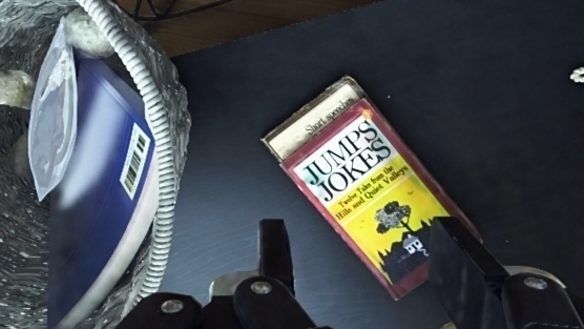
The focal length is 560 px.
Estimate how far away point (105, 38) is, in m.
0.457
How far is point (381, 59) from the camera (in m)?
0.539
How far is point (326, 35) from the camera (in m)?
0.540
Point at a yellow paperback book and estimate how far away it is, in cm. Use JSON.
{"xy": [363, 199], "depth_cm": 53.5}
